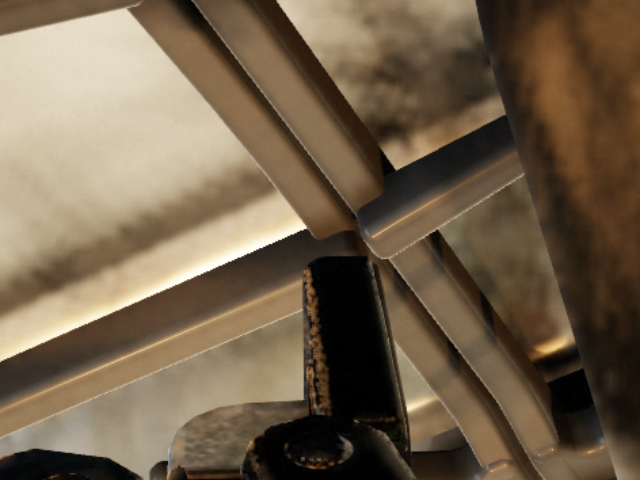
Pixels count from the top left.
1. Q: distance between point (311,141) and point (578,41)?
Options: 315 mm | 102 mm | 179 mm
102 mm
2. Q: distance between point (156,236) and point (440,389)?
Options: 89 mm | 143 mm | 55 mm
89 mm
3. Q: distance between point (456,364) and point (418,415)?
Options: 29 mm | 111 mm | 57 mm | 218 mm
57 mm
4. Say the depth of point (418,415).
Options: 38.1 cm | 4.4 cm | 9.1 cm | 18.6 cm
38.1 cm
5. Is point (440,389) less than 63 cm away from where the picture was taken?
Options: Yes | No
Yes
